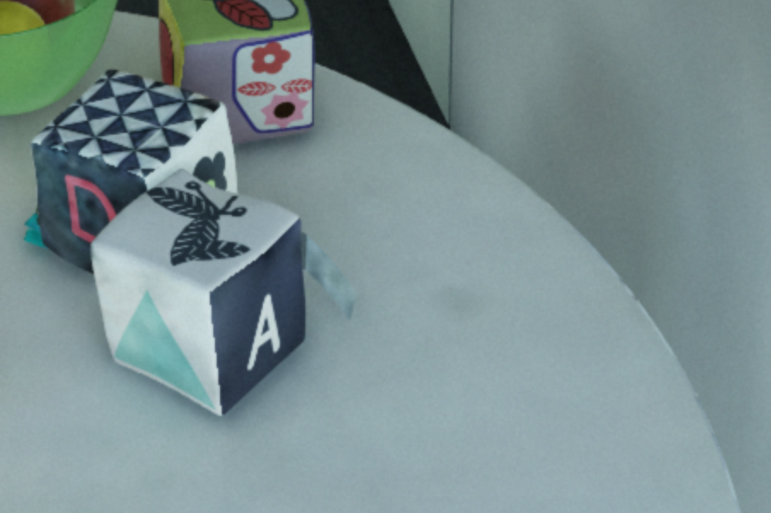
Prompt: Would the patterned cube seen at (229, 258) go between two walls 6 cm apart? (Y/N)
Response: N.

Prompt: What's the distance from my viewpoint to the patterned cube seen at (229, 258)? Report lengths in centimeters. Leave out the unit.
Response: 100.3

